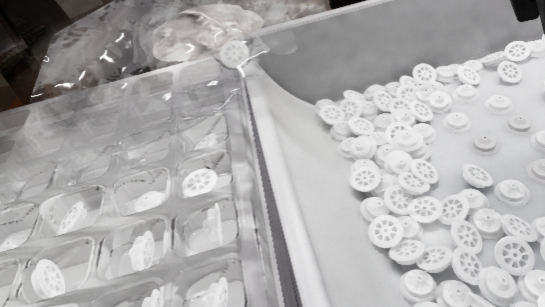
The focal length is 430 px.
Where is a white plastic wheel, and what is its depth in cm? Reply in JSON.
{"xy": [477, 147], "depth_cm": 40.8}
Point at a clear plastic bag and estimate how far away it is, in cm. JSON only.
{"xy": [217, 48], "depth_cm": 39.9}
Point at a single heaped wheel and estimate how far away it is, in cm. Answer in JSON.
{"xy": [459, 211], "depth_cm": 35.0}
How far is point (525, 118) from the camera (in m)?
0.425
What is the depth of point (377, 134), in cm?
43.6
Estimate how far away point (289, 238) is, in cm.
26.8
